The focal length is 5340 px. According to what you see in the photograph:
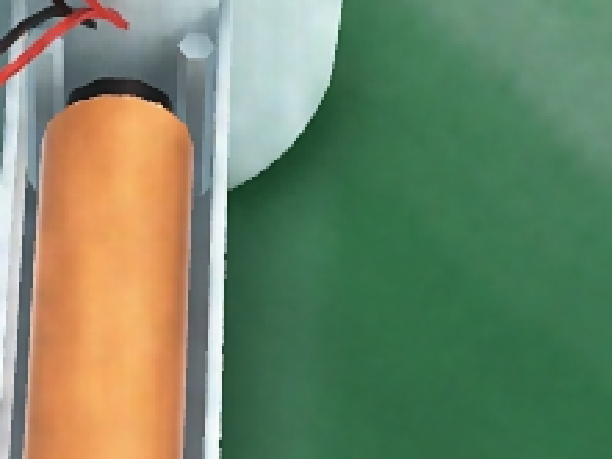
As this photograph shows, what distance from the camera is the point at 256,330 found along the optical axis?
0.65 metres

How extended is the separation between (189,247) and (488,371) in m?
0.05

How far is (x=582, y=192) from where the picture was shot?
2.210ft

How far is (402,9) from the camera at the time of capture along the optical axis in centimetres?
69.5

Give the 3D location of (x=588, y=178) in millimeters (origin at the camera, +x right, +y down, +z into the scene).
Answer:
(36, -6, 675)

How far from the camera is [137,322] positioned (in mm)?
606

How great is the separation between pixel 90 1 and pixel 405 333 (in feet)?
0.21

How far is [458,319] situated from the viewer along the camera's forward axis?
65.7 cm

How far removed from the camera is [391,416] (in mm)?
645

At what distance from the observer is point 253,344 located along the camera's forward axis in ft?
2.14

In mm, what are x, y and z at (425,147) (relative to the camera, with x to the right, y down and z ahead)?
(15, -10, 678)

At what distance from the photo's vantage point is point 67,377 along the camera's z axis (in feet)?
1.97

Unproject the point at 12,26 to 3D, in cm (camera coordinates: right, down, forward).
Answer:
(-3.5, -2.4, 63.0)

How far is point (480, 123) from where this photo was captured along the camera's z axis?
68.1 cm
